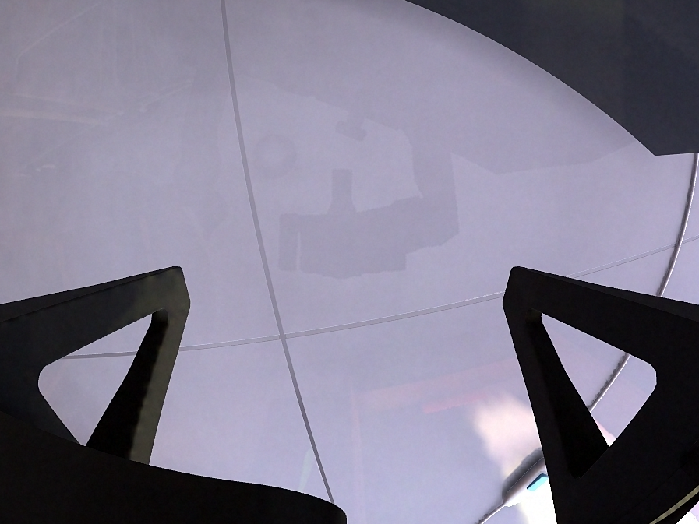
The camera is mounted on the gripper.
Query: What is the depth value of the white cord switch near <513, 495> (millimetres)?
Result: Looks like 246mm.
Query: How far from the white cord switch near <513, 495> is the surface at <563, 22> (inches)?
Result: I'd say 14.3in.
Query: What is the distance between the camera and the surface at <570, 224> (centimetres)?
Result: Roughly 21.4cm.
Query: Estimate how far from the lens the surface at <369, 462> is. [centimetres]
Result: I'd say 24.4cm.
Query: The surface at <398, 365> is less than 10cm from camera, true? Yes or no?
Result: no
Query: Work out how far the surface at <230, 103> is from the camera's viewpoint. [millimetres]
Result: Estimated at 194mm.
